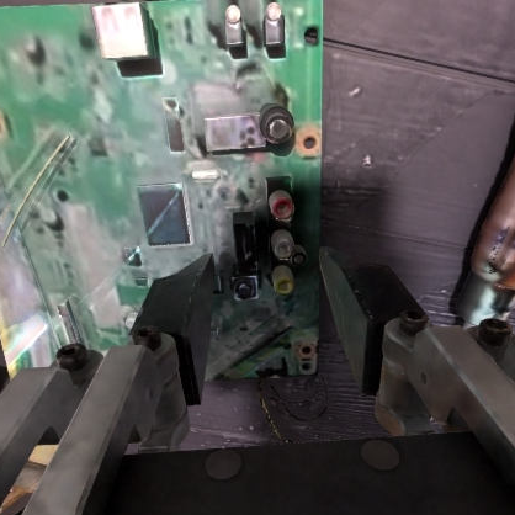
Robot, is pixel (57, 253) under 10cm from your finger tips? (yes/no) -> Yes.
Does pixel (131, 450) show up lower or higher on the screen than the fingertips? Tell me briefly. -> Pixel (131, 450) is lower in the frame.
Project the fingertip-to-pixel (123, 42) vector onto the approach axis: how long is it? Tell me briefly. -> The approach-axis offset between the TCP and pixel (123, 42) is 0.8cm.
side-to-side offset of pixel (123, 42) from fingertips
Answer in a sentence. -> With respect to the gripper tips, the lateral displacement of pixel (123, 42) is 4.2cm left.
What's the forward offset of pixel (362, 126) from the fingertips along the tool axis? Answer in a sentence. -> The gripper's remaining advance to be level with pixel (362, 126) is 2.8cm.
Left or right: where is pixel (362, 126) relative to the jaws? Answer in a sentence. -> Relative to the end effector, pixel (362, 126) falls on the right.
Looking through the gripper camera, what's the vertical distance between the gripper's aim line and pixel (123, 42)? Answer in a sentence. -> For the arm to point straight at pixel (123, 42), its up/down shift in the gripper's own frame is 6.4cm up.
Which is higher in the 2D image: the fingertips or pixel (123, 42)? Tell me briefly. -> Pixel (123, 42) is higher in the 2D image.
